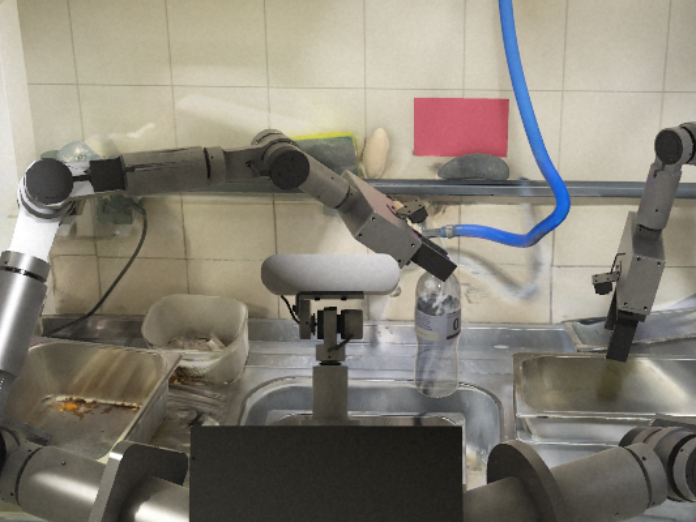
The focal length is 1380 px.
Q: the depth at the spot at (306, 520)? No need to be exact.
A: approximately 1.4 m
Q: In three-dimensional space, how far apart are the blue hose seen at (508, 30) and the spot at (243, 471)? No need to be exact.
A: approximately 0.9 m
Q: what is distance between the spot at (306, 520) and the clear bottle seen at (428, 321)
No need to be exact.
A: approximately 0.5 m
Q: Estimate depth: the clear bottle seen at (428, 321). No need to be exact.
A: approximately 1.9 m
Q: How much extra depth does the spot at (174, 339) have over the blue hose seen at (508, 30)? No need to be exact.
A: approximately 0.4 m
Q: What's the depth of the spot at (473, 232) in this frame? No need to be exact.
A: approximately 2.1 m
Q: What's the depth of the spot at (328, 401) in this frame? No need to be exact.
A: approximately 1.5 m
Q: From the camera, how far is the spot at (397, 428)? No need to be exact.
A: approximately 1.4 m
